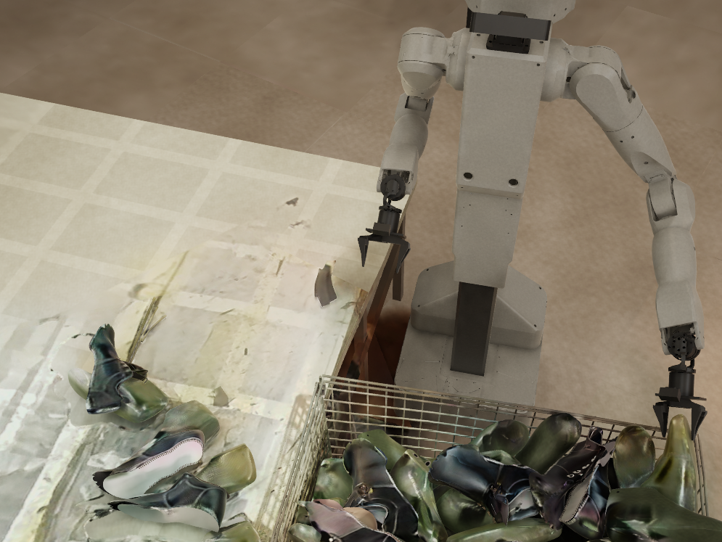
Could you work out the distance between the grey wire basket @ (318, 389) and the spot at (537, 429)? Round it.
0.6 metres

Could you work out the distance between the spot at (435, 382) and the spot at (151, 517)? Round it.
1.2 metres

Could you work out the distance between the spot at (512, 235) and the spot at (432, 345)? Round it.
0.8 metres

Could you work out the distance between the spot at (432, 100) and the spot at (335, 382)? Round it.
0.9 metres

How far does the grey wire basket @ (318, 389) lie from the point of view of this shot? Round it.
2.2 metres

Give me the range from the camera to the spot at (151, 517). Round it.
2.2 metres

